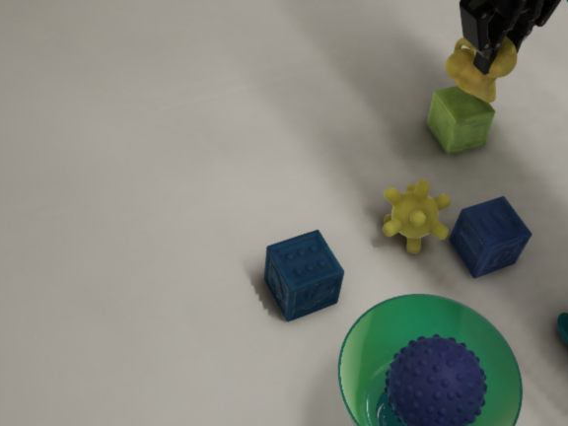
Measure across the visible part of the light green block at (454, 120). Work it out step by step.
True size: about 7.4 cm
Edge pixels: (429, 113), (488, 131)
Size in pixels = sqrt((488 - 429)^2 + (131 - 113)^2) = 62 px
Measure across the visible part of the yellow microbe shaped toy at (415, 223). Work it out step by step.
True size: about 7.6 cm
Edge pixels: (415, 253), (417, 182)
Size in pixels = sqrt((417 - 415)^2 + (253 - 182)^2) = 71 px
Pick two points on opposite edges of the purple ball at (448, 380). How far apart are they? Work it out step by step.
True size: about 8.4 cm
Edge pixels: (384, 380), (484, 380)
Size in pixels = 484 - 384 = 100 px
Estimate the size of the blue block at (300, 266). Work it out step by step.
True size: about 7.5 cm
Edge pixels: (289, 238), (318, 310)
Size in pixels = sqrt((318 - 289)^2 + (310 - 238)^2) = 78 px
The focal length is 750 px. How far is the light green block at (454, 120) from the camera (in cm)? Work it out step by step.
Distance = focal length * true size / size in pixels = 750 * 7.4 / 62 = 89.5 cm
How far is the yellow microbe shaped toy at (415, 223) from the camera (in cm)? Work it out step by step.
Distance = focal length * true size / size in pixels = 750 * 7.6 / 71 = 80.3 cm
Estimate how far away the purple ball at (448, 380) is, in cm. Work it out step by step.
Distance = focal length * true size / size in pixels = 750 * 8.4 / 100 = 63.0 cm
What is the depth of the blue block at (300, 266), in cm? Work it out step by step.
Distance = focal length * true size / size in pixels = 750 * 7.5 / 78 = 72.1 cm
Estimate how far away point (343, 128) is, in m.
0.873
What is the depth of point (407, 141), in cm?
87.8
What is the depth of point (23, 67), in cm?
84.6
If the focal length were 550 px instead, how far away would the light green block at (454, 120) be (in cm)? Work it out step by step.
Distance = focal length * true size / size in pixels = 550 * 7.4 / 62 = 65.6 cm
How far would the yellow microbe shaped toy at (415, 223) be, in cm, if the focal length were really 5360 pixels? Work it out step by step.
Distance = focal length * true size / size in pixels = 5360 * 7.6 / 71 = 573.7 cm
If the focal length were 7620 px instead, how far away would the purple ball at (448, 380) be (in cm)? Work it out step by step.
Distance = focal length * true size / size in pixels = 7620 * 8.4 / 100 = 640.1 cm
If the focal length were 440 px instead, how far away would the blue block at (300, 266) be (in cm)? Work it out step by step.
Distance = focal length * true size / size in pixels = 440 * 7.5 / 78 = 42.3 cm
